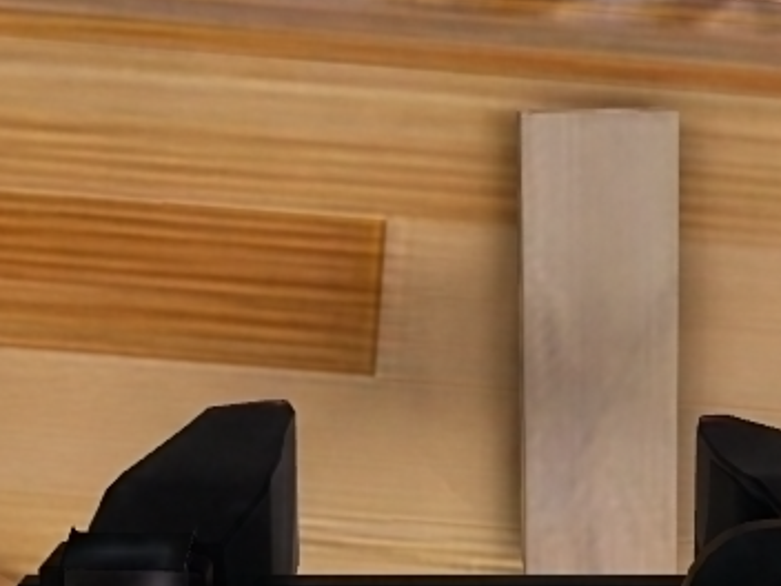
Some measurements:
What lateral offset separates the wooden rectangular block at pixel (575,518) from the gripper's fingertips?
right: 1.9 cm
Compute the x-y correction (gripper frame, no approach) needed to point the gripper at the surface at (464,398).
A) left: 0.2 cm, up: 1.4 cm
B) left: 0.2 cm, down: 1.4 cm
B) left: 0.2 cm, down: 1.4 cm
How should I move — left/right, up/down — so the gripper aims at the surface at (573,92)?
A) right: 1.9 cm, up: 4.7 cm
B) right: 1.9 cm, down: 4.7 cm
A) right: 1.9 cm, up: 4.7 cm
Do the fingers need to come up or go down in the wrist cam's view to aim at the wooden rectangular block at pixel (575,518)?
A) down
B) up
A) down
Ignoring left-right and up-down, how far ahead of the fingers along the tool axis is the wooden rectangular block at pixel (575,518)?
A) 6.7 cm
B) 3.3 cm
A) 6.7 cm
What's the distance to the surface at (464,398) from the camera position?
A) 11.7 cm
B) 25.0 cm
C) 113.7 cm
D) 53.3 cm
B) 25.0 cm
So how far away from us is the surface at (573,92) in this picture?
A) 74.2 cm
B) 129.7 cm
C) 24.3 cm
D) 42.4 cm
C) 24.3 cm
